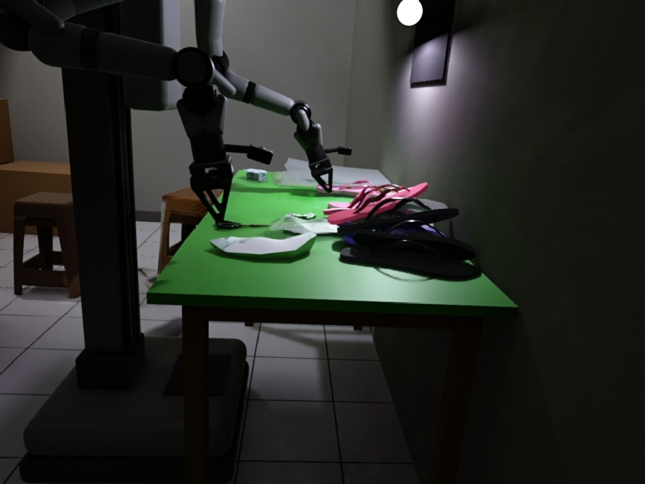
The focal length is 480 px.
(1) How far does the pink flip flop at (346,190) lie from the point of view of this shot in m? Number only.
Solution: 1.52
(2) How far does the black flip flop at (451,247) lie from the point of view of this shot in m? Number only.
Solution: 0.92
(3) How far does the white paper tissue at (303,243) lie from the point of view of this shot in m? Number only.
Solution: 0.92
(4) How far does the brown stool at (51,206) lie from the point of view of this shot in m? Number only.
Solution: 2.09
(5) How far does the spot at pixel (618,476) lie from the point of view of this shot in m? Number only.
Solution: 0.52
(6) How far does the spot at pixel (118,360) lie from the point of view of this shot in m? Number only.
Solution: 1.22
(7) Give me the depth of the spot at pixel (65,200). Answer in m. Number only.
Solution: 2.15
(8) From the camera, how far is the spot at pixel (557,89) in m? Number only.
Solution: 0.68
